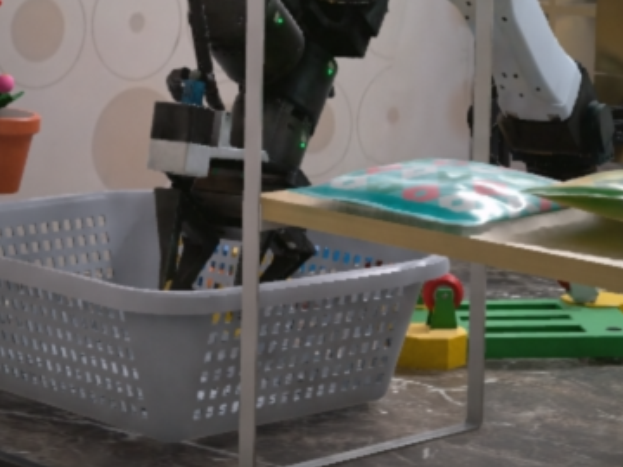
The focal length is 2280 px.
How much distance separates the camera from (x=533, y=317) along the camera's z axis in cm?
171.7

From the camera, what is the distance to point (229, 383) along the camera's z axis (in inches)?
55.39

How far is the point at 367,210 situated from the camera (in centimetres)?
126.3

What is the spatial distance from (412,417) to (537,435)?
8.8 centimetres

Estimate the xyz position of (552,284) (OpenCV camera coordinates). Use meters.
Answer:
(0.207, 0.044, 1.953)

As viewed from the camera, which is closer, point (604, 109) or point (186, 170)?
point (186, 170)

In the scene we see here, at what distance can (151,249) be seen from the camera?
1.720m

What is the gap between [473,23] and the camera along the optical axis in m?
1.880

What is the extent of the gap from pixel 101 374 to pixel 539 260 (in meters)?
0.373

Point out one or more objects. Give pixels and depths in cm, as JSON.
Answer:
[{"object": "teal candy bag", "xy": [499, 198], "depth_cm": 123.9}, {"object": "light grey plastic basket", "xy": [153, 334], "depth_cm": 136.8}]

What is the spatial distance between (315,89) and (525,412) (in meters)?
0.261

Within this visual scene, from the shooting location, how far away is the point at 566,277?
1.137m

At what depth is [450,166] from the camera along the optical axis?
4.212ft

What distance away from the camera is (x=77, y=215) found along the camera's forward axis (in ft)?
5.570

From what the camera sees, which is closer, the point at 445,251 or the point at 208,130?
the point at 445,251

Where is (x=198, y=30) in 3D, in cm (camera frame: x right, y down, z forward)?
(-7.2, -13.0, 145.4)

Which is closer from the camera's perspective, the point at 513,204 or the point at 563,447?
the point at 513,204

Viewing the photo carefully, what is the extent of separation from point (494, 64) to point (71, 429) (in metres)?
0.622
